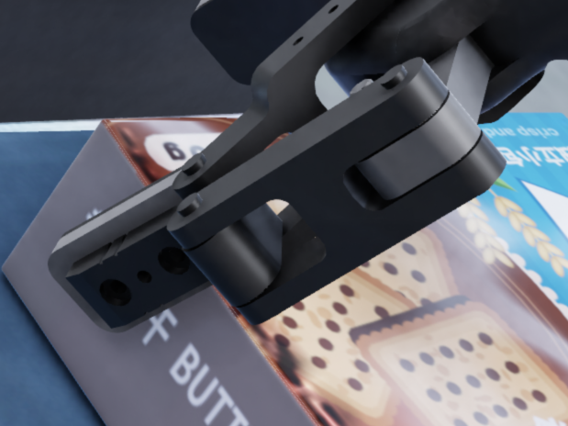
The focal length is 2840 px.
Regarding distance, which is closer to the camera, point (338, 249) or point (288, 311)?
point (338, 249)

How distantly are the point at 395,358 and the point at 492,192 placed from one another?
0.083 metres

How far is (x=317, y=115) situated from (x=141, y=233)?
1.64 inches

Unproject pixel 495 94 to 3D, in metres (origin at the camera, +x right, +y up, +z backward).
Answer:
(0.038, 0.022, -0.515)

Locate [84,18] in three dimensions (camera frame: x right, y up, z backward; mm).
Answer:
(-56, 54, -792)

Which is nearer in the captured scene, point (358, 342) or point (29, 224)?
point (358, 342)

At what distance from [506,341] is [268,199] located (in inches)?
4.47

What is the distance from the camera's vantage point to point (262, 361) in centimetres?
55.2

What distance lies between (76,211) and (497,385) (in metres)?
0.094

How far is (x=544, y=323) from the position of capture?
614 mm

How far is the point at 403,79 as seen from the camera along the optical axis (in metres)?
0.491

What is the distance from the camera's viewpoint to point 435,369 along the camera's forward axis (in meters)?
0.579

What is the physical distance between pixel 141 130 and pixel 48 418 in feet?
0.205

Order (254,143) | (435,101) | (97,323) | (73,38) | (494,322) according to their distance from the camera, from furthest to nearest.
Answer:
1. (73,38)
2. (494,322)
3. (97,323)
4. (254,143)
5. (435,101)

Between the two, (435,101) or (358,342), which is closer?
(435,101)

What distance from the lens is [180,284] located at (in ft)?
1.778

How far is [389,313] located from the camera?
1.921ft

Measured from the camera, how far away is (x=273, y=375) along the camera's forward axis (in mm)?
550

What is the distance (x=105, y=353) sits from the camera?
580mm

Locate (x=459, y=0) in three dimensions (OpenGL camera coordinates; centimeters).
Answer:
(3.2, 3.8, -51.1)

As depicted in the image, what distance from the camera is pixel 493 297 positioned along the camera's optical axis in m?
0.612

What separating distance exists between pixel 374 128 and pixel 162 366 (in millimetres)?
98

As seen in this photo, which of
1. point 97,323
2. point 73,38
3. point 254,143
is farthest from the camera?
point 73,38
